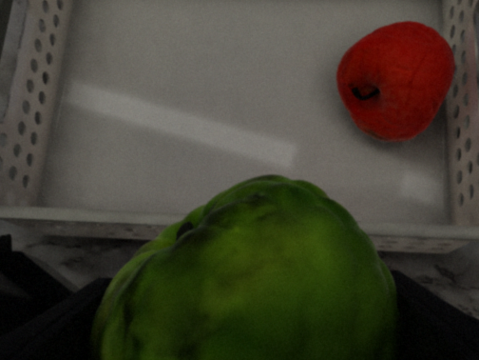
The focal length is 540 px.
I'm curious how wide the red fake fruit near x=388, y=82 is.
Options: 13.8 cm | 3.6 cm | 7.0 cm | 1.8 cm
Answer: 7.0 cm
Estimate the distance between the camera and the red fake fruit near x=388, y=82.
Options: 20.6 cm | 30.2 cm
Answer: 30.2 cm
